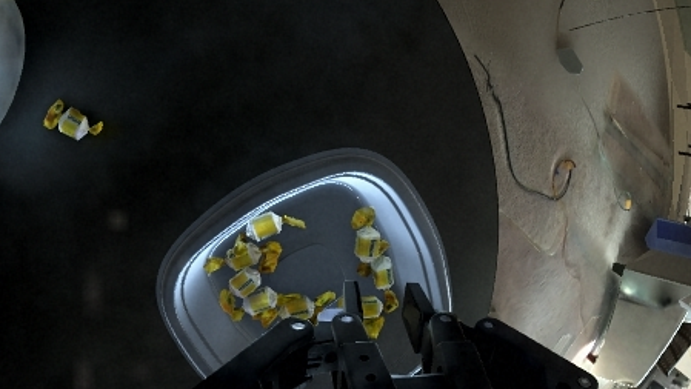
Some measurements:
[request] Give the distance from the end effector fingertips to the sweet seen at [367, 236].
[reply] The sweet seen at [367, 236] is located 63 millimeters from the end effector's fingertips.
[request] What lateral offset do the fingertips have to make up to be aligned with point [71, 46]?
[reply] The left/right gap between the gripper fingers and point [71, 46] measures 212 millimeters to the left.
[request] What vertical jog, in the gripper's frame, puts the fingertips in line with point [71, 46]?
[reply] Looking through the wrist camera, the vertical separation between the gripper's forward line and point [71, 46] is 168 millimeters up.
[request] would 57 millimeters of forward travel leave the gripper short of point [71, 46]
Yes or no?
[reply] No
